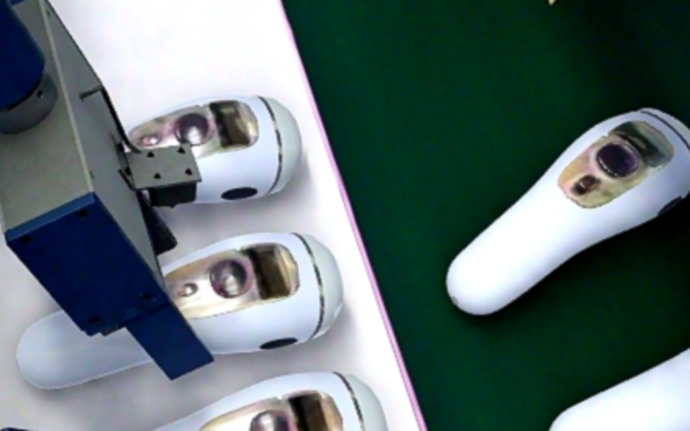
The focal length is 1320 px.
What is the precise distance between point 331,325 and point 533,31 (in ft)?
0.880

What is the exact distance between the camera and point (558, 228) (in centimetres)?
79.0

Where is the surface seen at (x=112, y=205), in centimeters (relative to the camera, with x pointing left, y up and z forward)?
(10.5, 0.4, 59.1)

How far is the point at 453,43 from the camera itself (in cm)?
90.4

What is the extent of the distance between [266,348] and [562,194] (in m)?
0.204

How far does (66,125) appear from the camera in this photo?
594mm

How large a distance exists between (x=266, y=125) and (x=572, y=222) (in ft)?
0.634

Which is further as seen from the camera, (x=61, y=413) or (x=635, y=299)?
(x=635, y=299)

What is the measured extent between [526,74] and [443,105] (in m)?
0.065

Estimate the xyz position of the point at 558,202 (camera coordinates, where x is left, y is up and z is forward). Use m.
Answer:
(-0.129, 0.008, 0.796)

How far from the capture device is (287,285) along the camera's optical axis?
0.741 m

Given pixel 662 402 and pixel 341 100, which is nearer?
pixel 662 402

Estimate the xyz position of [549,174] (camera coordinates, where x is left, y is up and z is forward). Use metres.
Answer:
(-0.126, 0.025, 0.813)

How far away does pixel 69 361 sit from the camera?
73.2cm

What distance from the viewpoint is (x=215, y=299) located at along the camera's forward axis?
73.3 cm

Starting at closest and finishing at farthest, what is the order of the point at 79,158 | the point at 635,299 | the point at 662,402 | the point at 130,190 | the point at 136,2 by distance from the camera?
the point at 79,158, the point at 130,190, the point at 662,402, the point at 635,299, the point at 136,2

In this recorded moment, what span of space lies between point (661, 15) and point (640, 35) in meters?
0.025

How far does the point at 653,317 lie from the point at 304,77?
273mm

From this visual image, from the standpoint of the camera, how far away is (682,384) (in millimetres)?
749

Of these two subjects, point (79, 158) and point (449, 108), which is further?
point (449, 108)

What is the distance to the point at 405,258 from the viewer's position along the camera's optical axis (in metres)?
0.825

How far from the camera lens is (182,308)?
2.400 feet

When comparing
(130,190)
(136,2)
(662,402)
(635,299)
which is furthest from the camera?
(136,2)
